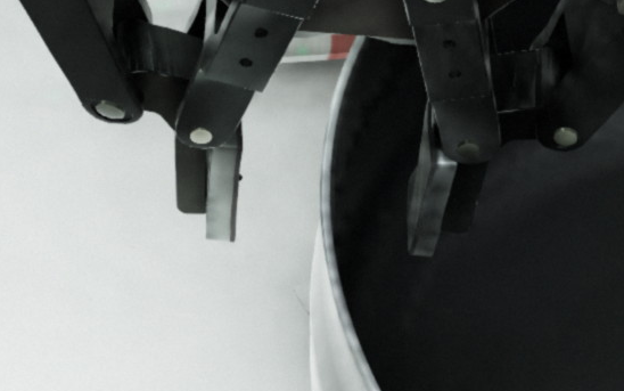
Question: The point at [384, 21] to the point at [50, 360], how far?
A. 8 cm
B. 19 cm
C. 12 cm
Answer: B.

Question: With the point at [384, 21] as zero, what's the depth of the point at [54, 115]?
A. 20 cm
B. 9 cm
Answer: A.

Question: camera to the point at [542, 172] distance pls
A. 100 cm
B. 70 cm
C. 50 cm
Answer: C.

